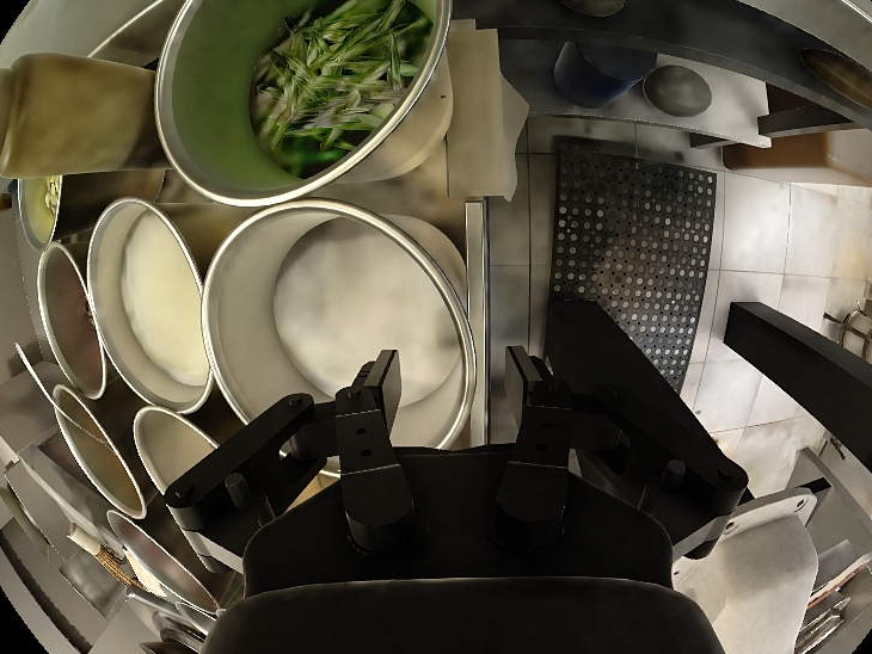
[request] How far ahead of the fingertips, along the approach axis, is the spot at x=326, y=223? Tell me briefly.
[reply] Roughly 29 mm ahead of the tips.
[request] Question for the scene: gripper goes 10 mm ahead in its facing direction — is the spot at x=198, y=382 still beyond it? Yes or no?
[reply] yes
[request] Left or right: which way must the jaws travel to line up with the spot at x=326, y=223? Tell me briefly.
[reply] Easy: left.
[request] Need the left-right offset of the spot at x=198, y=382 wrt the fingertips. Tell me briefly.
[reply] Maybe 152 mm to the left.
[request] What's the horizontal offset of the spot at x=374, y=313 from the tool tip in this view? Tell me briefly.
[reply] Approximately 37 mm to the left.
[request] tell me up or down in the wrist image to point at the spot at x=374, y=313
Tell me briefly.
[reply] Up.
[request] After a 50 mm push forward along its pointing axis, is the end effector still shy of the spot at x=374, y=313? Yes or no?
[reply] no
